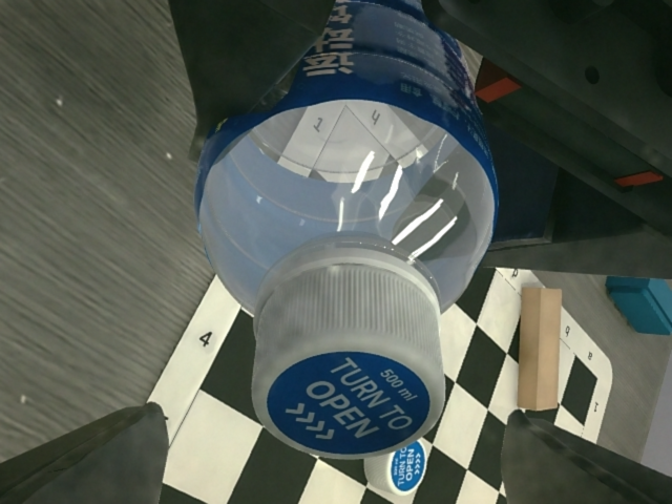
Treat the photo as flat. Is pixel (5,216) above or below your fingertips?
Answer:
In the photo, pixel (5,216) is above the fingertips.
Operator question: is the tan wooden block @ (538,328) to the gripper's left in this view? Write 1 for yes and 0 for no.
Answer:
0
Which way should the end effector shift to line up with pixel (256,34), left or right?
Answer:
Left for pixel (256,34).
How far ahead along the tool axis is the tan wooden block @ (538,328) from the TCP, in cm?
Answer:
Still 22.6 cm.
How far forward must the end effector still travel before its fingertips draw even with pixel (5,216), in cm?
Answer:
Close to 11.4 cm.
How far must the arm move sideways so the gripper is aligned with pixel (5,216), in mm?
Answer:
From here, 108 mm to the left.
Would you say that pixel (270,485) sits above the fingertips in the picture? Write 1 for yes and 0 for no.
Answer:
0.
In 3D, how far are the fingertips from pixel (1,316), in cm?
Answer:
My estimate: 15.9 cm.
